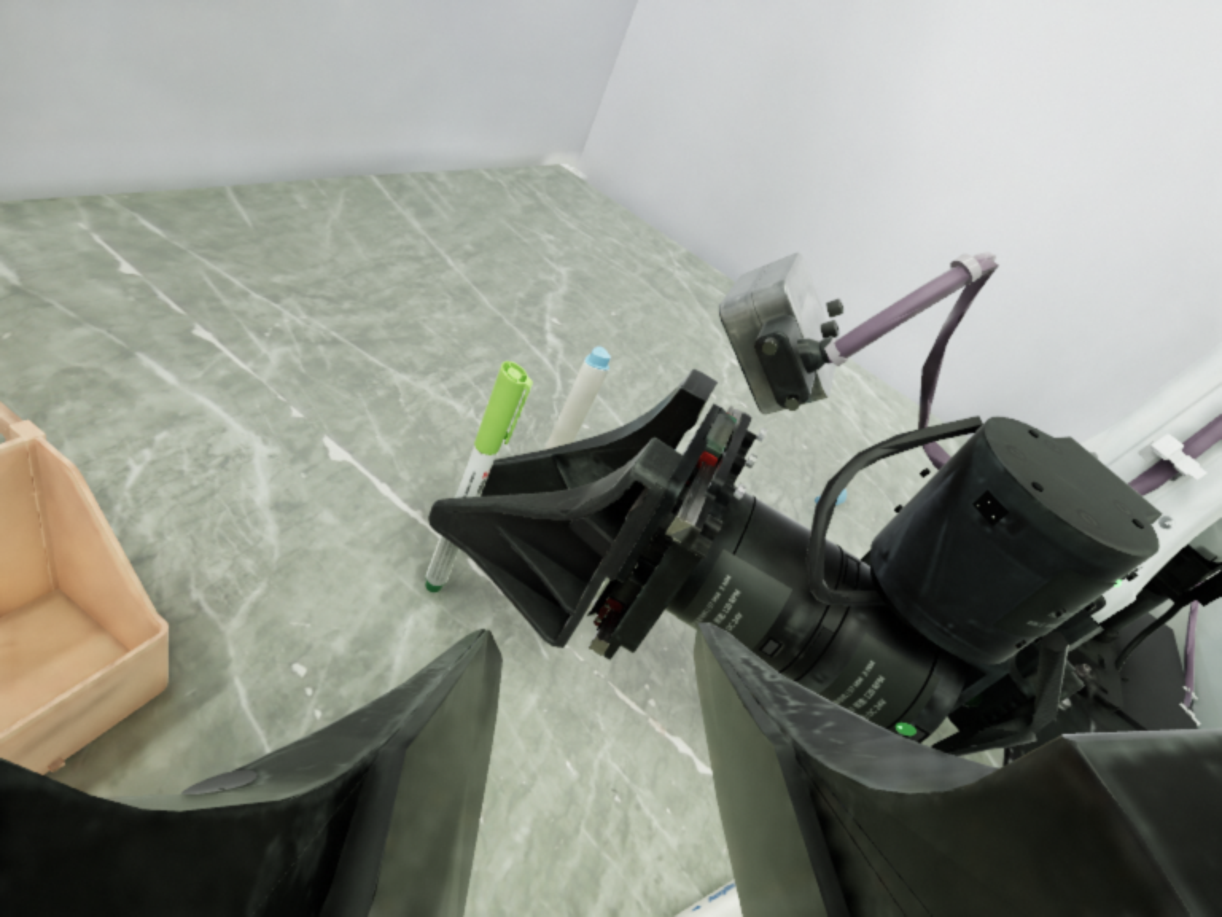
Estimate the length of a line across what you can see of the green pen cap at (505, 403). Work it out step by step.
Physical size ~ 4.1 cm
Endpoints: (486, 455), (520, 366)
Size in the image = sqrt((520 - 486)**2 + (455 - 366)**2) = 95 px
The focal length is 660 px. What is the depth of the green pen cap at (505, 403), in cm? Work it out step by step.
Distance from the camera = focal length * physical size / size in the image = 660 * 4.1 / 95 = 28.5 cm
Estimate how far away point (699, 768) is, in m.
0.325
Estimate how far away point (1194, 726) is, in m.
0.509
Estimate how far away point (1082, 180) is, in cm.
69.4
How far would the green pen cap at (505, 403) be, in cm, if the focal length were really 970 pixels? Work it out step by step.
Distance from the camera = focal length * physical size / size in the image = 970 * 4.1 / 95 = 41.9 cm
